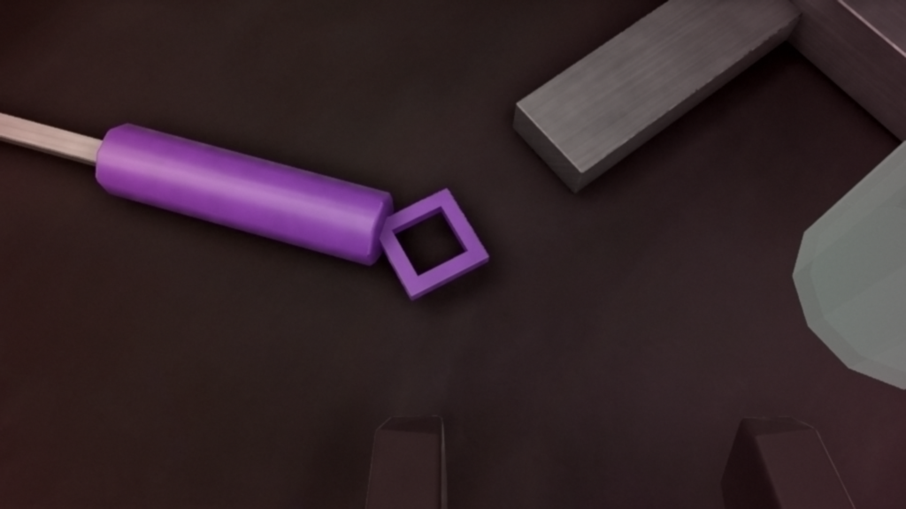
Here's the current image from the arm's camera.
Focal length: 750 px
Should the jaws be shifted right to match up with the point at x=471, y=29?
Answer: No
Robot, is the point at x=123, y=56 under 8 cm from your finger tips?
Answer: No
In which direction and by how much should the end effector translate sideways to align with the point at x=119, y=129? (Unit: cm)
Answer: Looks like 9 cm left.
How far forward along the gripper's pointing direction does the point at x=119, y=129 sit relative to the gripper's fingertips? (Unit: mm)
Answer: 91 mm from the fingertips.
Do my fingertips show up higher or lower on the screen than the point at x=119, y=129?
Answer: The fingertips are lower in the photo.
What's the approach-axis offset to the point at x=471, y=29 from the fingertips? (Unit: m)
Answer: Roughly 0.13 m.
